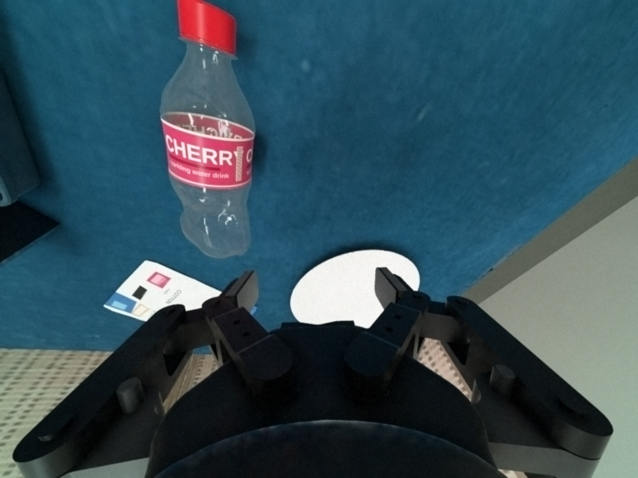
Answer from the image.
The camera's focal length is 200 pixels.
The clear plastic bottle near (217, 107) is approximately 58 millimeters in width.
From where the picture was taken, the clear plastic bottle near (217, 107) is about 124 millimeters away.
